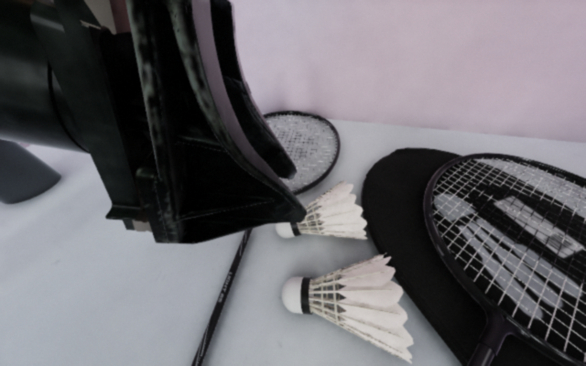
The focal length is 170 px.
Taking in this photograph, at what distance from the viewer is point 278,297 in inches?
6.25

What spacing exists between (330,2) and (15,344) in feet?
1.67

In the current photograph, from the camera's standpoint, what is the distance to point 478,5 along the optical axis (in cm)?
22.9

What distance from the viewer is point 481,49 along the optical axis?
0.26 metres

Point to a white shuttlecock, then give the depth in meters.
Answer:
(381,320), 0.107 meters

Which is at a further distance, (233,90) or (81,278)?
(81,278)

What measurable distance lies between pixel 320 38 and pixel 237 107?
10.92 inches

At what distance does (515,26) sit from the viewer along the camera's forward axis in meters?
0.23

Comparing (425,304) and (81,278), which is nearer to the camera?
(425,304)

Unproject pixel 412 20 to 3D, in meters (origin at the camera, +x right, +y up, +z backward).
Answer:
(0.173, 0.235, -0.253)

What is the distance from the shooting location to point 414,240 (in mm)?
176

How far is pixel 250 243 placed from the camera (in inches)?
7.67

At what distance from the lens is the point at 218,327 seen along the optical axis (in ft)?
0.48

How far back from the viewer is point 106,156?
62 mm

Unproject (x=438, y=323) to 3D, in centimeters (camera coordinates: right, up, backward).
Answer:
(10.9, -10.6, -13.1)

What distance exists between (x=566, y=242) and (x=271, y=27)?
1.517 feet

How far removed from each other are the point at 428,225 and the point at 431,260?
32 mm

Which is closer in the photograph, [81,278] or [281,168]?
[281,168]

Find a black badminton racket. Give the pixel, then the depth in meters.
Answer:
(480,358), 0.106 meters
